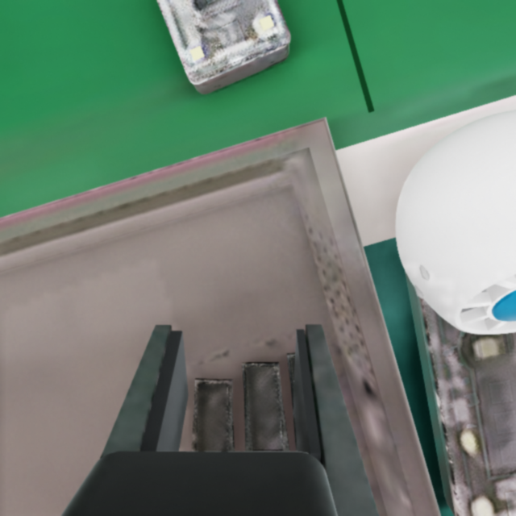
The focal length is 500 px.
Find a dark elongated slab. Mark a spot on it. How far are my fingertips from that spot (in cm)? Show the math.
Where the fingertips would meet: at (239, 363), depth ~ 13.2 cm
Dark elongated slab: at (206, 436), depth ~ 20.3 cm
Ahead = object depth - fingertip depth = 20.3 - 13.2 = 7.1 cm
Right of the fingertips ~ -1.6 cm
Down from the fingertips ~ 4.5 cm
Distance = sqrt(ahead**2 + right**2 + down**2) = sqrt(7.1**2 + (-1.6)**2 + 4.5**2) = 8.6 cm
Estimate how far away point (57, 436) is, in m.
0.21
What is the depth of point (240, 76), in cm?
20.7
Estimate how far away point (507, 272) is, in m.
0.12
